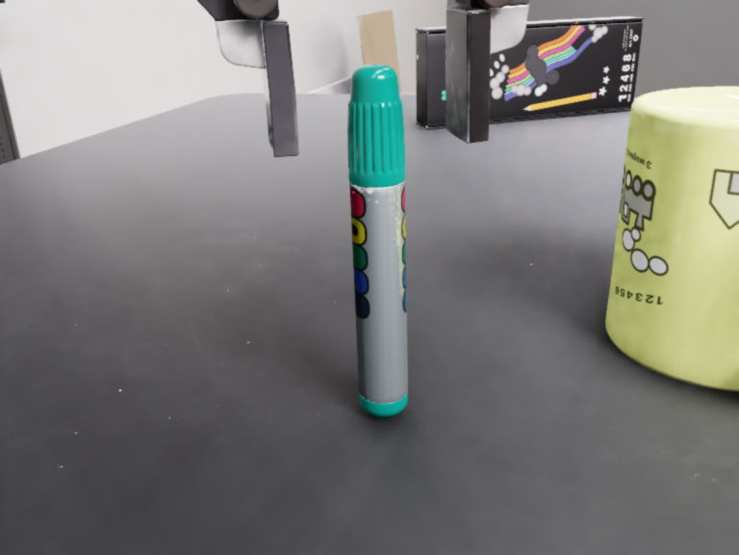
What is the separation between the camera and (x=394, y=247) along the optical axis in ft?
0.713

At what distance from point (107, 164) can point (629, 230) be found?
0.490 m

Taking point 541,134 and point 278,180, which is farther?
point 541,134

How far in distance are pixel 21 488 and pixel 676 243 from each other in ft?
0.760

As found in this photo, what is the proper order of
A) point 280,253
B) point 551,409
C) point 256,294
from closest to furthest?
point 551,409 → point 256,294 → point 280,253

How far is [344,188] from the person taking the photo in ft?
1.704

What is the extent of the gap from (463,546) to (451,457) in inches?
1.51

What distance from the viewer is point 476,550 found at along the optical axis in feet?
0.612

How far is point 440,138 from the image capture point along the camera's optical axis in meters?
0.672

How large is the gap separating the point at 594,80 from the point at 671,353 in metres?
0.552

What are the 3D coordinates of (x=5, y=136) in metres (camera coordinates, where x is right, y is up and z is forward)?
(-0.588, 0.227, 1.121)

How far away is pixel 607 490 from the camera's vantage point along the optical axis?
0.207m

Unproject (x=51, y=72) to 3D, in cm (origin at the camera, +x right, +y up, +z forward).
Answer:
(-54.9, 35.3, 120.0)

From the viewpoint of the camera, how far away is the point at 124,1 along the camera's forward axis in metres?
1.357

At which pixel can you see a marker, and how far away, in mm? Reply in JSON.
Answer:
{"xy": [386, 332], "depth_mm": 227}

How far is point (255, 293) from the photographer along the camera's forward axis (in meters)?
0.347

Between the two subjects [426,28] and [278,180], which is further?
[426,28]

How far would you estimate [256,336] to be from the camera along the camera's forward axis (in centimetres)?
30.4
